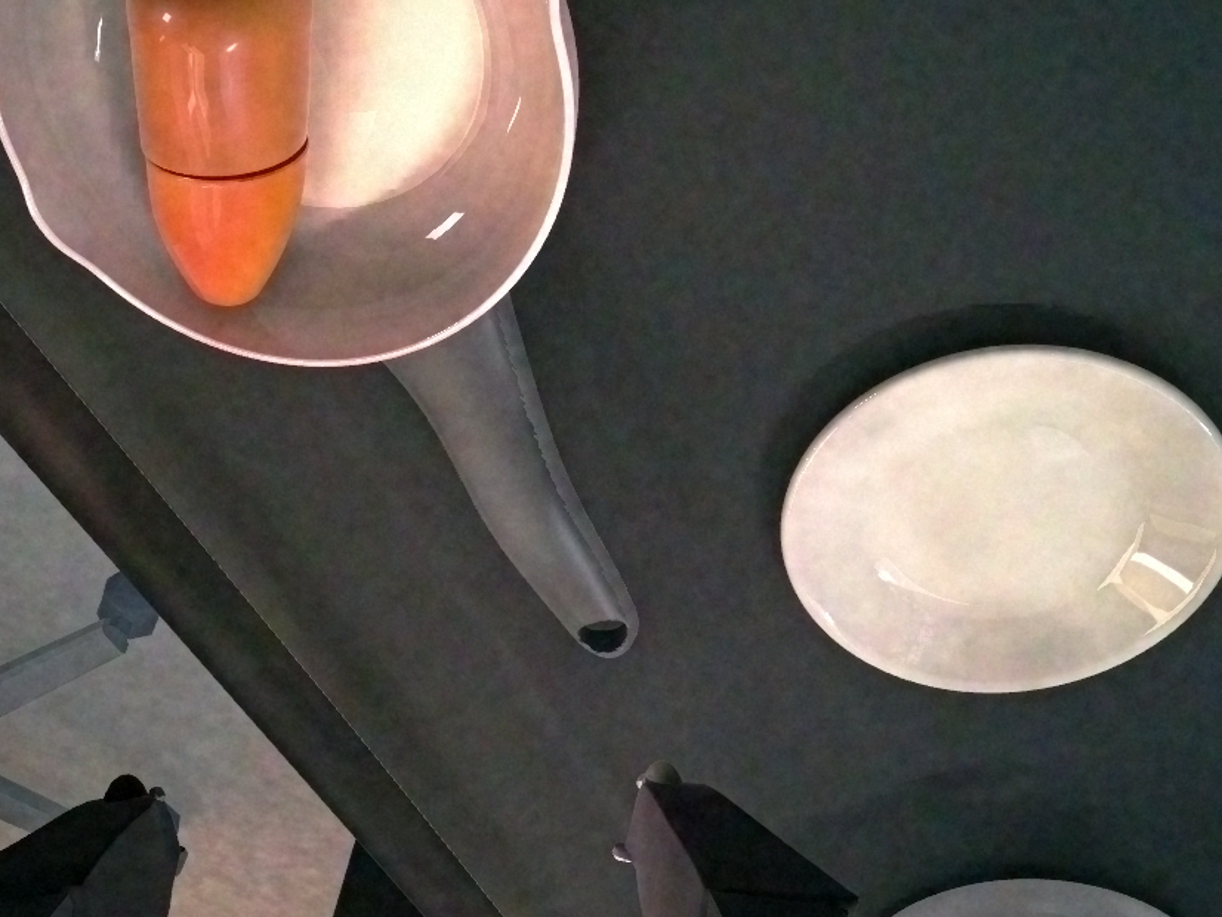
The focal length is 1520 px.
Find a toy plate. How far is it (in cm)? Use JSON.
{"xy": [1060, 491], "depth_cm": 34.6}
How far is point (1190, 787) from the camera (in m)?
0.401
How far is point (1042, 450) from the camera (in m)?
0.340
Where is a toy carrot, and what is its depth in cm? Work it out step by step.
Location: (219, 95)
Endpoints: (143, 153), (307, 153)
Span in pixels = 307 − 143 = 164 px
Real span ≈ 3.2 cm
Distance = focal length × real span ÷ span in pixels = 1520 × 3.2 ÷ 164 = 29.7 cm
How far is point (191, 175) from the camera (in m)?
0.295
